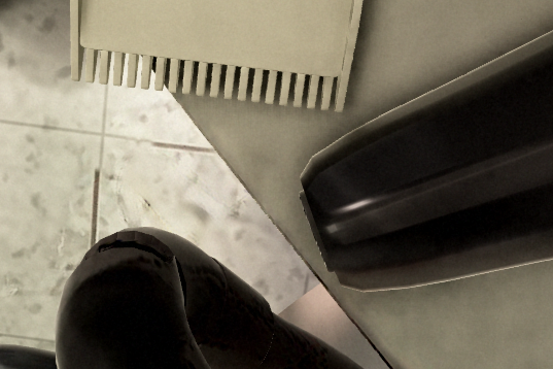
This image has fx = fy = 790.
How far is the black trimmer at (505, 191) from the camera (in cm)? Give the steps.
Real size ≈ 3.2 cm
Edges: (451, 81), (540, 261)
Size in the image = √((540 − 451)² + (261 − 81)²) = 201 px
Distance = focal length × real size / size in the image = 790 × 3.2 / 201 = 12.6 cm
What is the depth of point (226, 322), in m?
0.25
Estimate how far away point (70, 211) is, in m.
1.20
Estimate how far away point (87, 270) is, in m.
0.20
